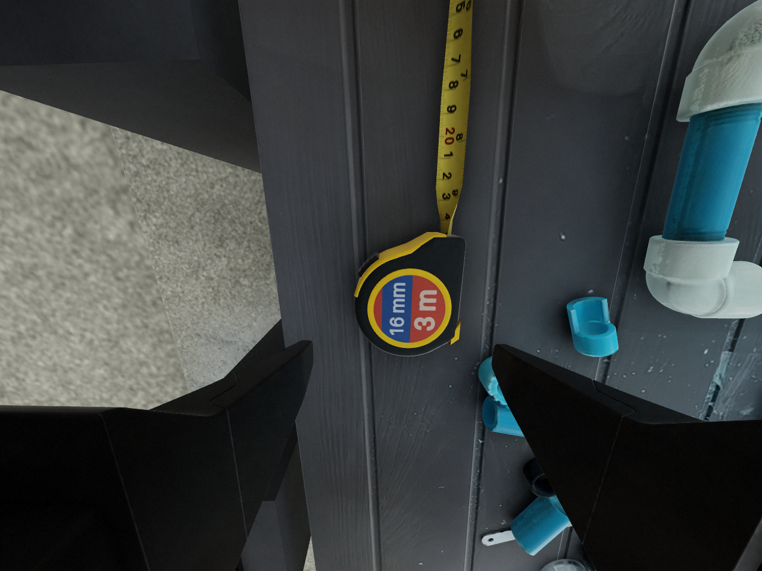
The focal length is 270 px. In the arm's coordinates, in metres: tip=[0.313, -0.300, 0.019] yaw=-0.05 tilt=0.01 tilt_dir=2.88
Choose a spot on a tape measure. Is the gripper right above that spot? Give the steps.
Tape measure: at (408, 303)
Where the gripper would land: (398, 325)
Offset right in the image ~ 0.004 m
Offset up in the image ~ 0.012 m
Image right, in the arm's axes = (cos(yaw), sin(yaw)) = (cos(-0.05), sin(-0.05)) = (0.999, -0.050)
Image up, in the arm's axes = (-sin(yaw), cos(yaw)) = (0.050, 0.999)
Move = offset right * image right + offset up * image up = 0.004 * (0.999, -0.050) + 0.012 * (0.050, 0.999) = (0.005, 0.012) m
Target = tip + move = (0.313, -0.300) + (0.005, 0.012) = (0.318, -0.288) m
Distance to move = sqrt(0.005**2 + 0.012**2) = 0.013 m
Lined up (within 0.02 m)? 0.013 < 0.02, so yes
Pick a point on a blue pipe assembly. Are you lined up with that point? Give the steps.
Blue pipe assembly: at (677, 281)
Where the gripper would land: (398, 325)
Offset right in the image ~ 0.140 m
Offset up in the image ~ 0.025 m
Image right, in the arm's axes = (cos(yaw), sin(yaw)) = (cos(-0.05), sin(-0.05)) = (0.999, -0.050)
Image up, in the arm's axes = (-sin(yaw), cos(yaw)) = (0.050, 0.999)
Move = offset right * image right + offset up * image up = 0.140 * (0.999, -0.050) + 0.025 * (0.050, 0.999) = (0.141, 0.018) m
Target = tip + move = (0.313, -0.300) + (0.141, 0.018) = (0.454, -0.282) m
Distance to move = sqrt(0.141**2 + 0.018**2) = 0.142 m
Lined up (within 0.02 m)? 0.142 >= 0.02, so no
